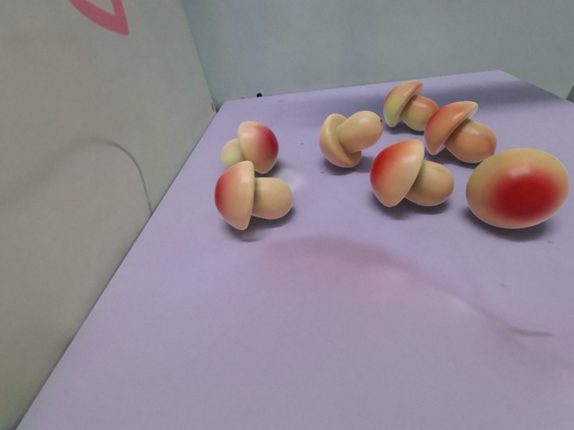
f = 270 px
Is it the case that the point at [339, 121] lies farther from the camera than the point at [376, 160]? (Y/N)
Y
Camera-wise, the pale yellow mushroom at [351, 131] or the point at [249, 183], which is closer?
point at [249, 183]
Depth to the point at [390, 176], please. (Unit: mm) Leave out the unit.
242
